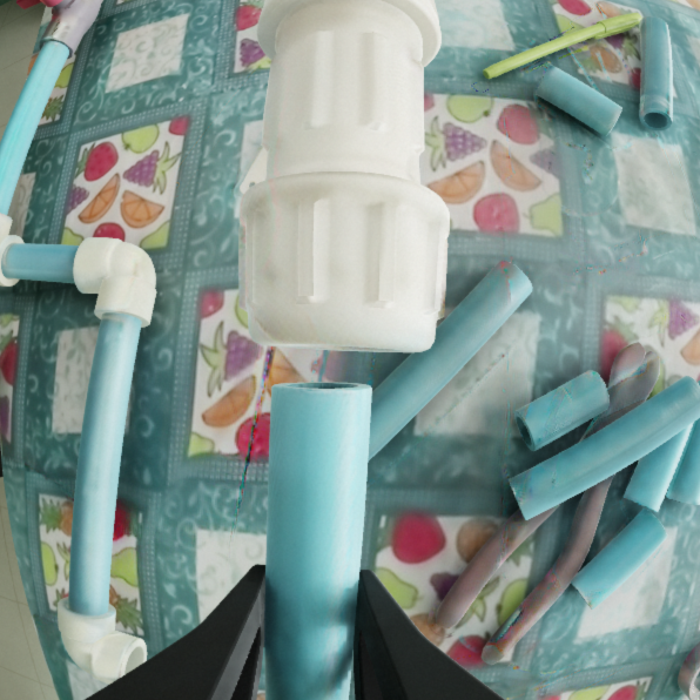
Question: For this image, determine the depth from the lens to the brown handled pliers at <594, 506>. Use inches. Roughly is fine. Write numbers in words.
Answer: eight inches

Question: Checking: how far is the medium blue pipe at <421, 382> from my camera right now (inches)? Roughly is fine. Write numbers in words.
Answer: eight inches

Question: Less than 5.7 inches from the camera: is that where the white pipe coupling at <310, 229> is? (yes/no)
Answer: yes

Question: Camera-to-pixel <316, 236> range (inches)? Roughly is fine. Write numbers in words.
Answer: three inches

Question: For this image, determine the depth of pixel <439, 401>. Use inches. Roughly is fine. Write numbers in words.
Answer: eight inches

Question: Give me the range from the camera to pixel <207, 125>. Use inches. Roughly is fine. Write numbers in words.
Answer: nine inches

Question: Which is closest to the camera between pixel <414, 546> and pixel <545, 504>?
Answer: pixel <545, 504>

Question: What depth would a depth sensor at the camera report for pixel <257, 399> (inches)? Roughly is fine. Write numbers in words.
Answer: nine inches

